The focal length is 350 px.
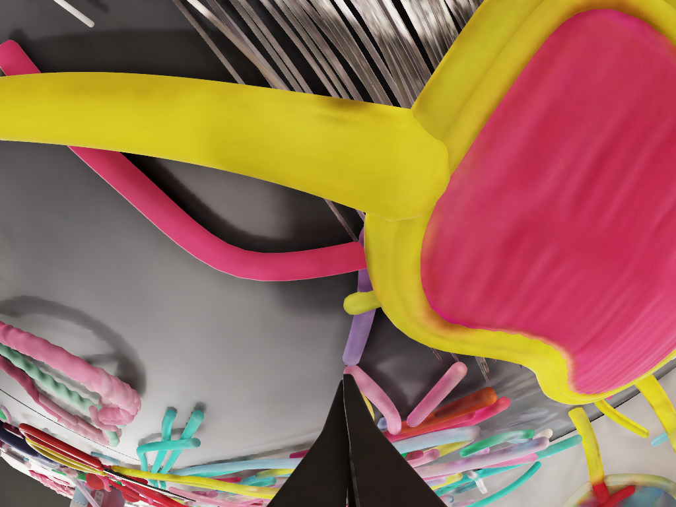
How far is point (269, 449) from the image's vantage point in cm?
19.3

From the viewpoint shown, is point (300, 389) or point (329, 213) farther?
point (300, 389)

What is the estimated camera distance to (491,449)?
0.215 meters

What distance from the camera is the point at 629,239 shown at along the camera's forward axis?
0.059m

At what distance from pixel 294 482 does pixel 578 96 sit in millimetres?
95

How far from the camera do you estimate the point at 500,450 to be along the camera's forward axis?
14.3cm

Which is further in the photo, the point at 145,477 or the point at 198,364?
the point at 145,477

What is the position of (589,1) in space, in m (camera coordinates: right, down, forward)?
(0.038, -0.038, 0.033)

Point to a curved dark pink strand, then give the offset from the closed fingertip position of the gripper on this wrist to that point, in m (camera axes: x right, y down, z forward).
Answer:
(331, 261), offset (-0.005, -0.048, -0.041)

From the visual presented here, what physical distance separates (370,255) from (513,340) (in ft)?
0.159

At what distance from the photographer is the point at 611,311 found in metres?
0.074

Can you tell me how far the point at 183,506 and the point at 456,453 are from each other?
0.302 metres

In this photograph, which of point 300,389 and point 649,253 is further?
point 300,389

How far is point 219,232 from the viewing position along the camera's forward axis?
0.085 metres

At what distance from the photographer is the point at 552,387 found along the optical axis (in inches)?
4.13

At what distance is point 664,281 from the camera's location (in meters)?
0.065

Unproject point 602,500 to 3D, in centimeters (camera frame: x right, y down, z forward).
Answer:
(16.7, 15.6, 13.5)

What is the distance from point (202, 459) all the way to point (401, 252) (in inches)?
9.73

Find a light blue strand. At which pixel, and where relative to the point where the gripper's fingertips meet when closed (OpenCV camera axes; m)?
(419,443), offset (0.033, 0.034, 0.011)
